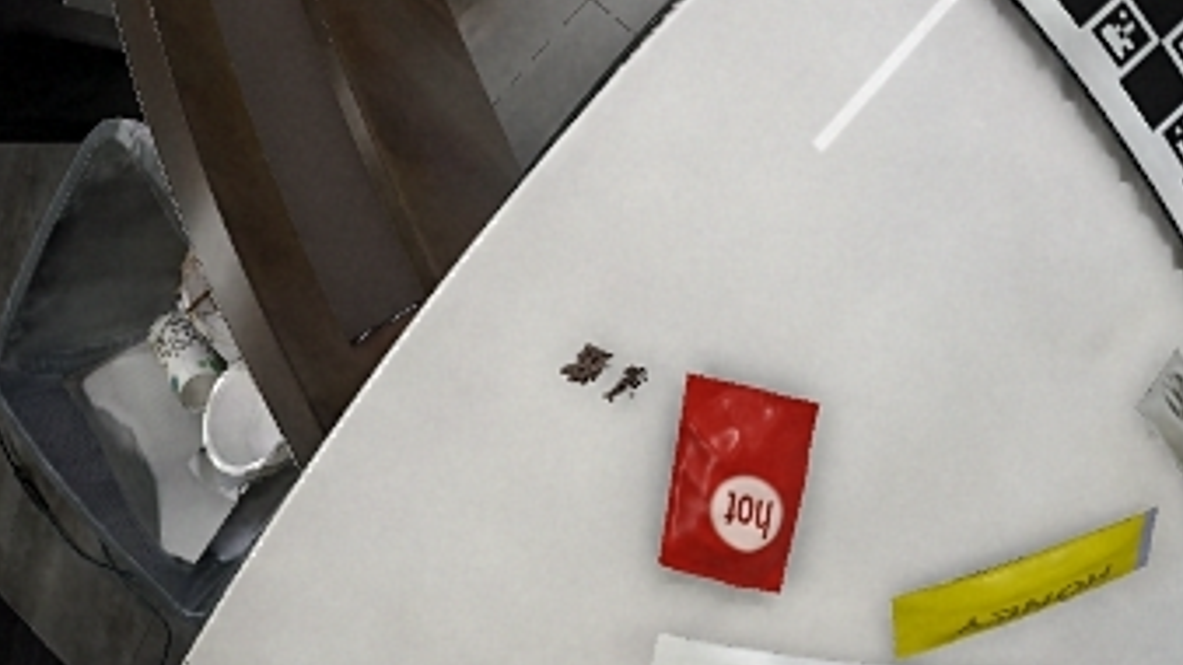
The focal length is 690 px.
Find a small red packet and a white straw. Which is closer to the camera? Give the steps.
Small red packet: at (705, 530), depth ≈ 18.5 cm
White straw: at (691, 663), depth ≈ 20.6 cm
Comparison: 18.5 < 20.6
Closer: small red packet
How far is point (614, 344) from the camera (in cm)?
18.8
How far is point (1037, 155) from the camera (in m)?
0.18
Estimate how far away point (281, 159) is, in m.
0.30
